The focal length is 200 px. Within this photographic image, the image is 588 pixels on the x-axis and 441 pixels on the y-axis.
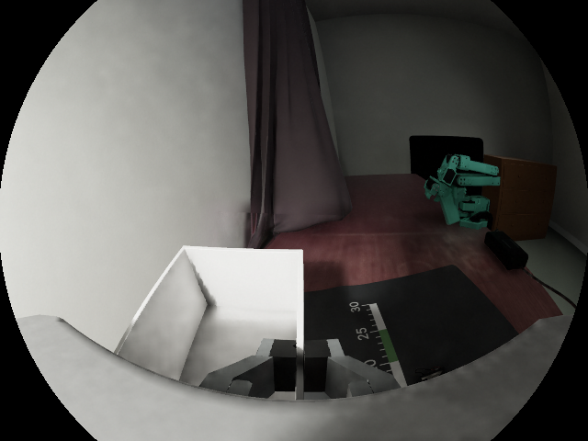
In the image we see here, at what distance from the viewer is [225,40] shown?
1.074ft

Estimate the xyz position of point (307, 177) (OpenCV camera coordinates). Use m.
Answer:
(0.037, -0.118, 0.554)

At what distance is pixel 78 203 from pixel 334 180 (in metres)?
0.596

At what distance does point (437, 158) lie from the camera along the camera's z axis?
3.236 ft

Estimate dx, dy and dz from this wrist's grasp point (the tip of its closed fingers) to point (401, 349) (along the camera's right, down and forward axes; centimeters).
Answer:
(11.9, 8.9, 9.9)

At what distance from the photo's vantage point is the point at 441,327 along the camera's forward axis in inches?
7.25

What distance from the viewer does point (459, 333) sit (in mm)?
163

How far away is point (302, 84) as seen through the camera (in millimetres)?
583

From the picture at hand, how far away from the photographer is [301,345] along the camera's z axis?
0.070 meters

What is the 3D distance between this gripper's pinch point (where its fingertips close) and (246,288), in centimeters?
7.6

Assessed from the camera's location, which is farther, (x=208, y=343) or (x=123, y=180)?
(x=123, y=180)

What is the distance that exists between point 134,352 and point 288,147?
568mm

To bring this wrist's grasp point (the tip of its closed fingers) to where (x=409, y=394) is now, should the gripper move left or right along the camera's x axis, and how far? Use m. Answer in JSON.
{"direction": "right", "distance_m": 0.021}

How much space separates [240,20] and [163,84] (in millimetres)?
388

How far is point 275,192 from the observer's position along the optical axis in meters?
0.560

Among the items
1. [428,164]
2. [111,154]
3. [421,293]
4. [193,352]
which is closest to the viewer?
[193,352]

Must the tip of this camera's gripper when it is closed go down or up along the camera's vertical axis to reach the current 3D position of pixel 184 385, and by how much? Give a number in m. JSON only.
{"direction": "up", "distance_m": 0.022}

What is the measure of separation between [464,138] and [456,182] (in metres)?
0.808

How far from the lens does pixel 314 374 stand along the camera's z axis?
0.059 meters

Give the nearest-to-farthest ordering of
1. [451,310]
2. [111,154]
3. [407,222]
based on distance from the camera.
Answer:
[111,154], [451,310], [407,222]

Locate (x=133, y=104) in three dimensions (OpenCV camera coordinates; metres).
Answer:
(-0.211, -0.153, 0.177)

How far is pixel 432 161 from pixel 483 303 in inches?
44.32

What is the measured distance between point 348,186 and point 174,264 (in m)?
0.981

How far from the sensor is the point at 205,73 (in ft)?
0.965

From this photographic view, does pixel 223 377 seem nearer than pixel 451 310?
Yes

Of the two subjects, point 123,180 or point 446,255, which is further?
point 446,255

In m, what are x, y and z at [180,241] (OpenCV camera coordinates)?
(-0.171, 0.031, 0.274)
